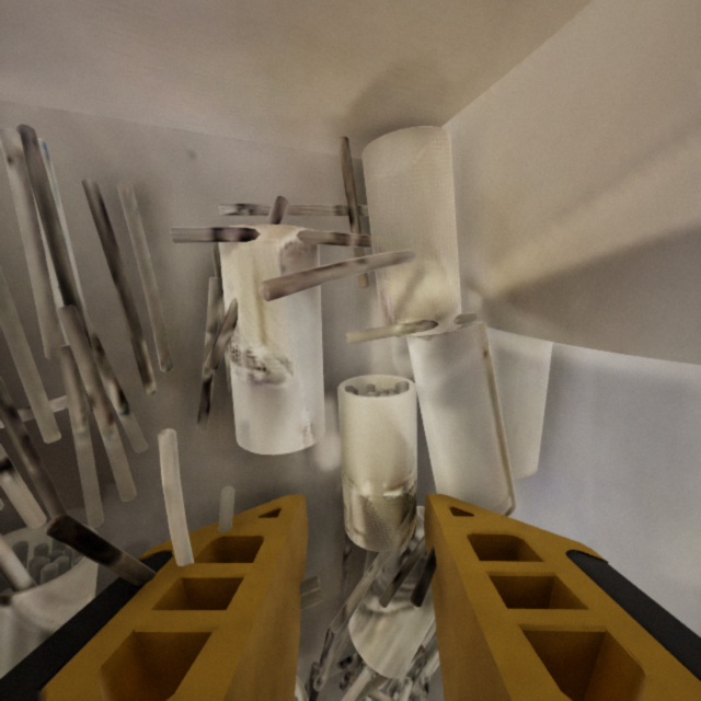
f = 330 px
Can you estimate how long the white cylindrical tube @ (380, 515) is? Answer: 45 millimeters.
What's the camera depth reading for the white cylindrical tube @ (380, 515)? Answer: 82 millimeters.
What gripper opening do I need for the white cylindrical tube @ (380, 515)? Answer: 20 millimeters.
